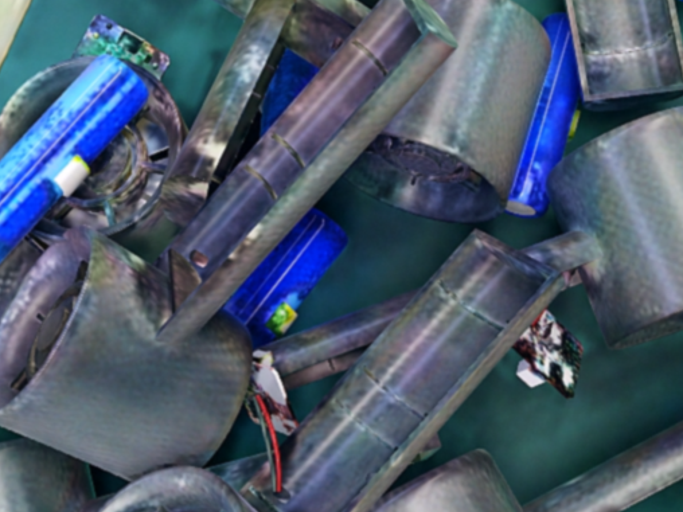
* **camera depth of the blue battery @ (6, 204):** 11in
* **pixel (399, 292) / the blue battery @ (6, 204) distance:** 5in
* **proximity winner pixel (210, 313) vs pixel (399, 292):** pixel (210, 313)
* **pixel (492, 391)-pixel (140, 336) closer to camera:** pixel (140, 336)
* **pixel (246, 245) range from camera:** 10in
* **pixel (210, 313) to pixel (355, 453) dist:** 2in
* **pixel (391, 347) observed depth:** 12in
